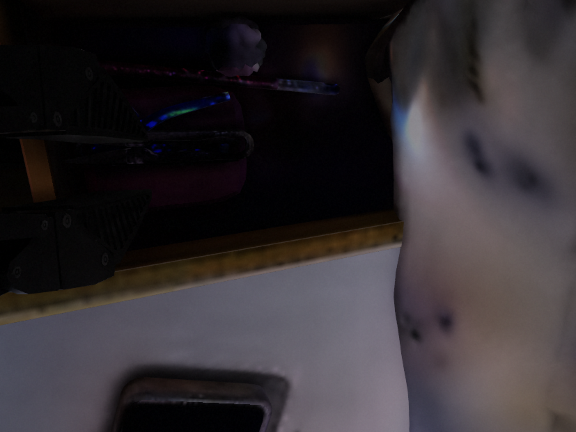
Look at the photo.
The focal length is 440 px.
<question>depth check: the pen at x=305, y=85 vs the black scissors at x=120, y=156, which is farther</question>
<answer>pen</answer>
<question>Is the shiny blue accessory at x=159, y=119 more in the foreground than the spot at x=331, y=185? (Y/N)</question>
<answer>Y</answer>
<question>From where this photo was taken, how far away is the spot at x=386, y=2 in mm? Just the number.</question>
<answer>285</answer>
<question>Given the spot at x=536, y=131 and the spot at x=355, y=28, return the one closer to the camera.</question>
<answer>spot at x=536, y=131</answer>
<question>Under 420 mm from the camera, the spot at x=212, y=83? (Y/N)</question>
<answer>Y</answer>
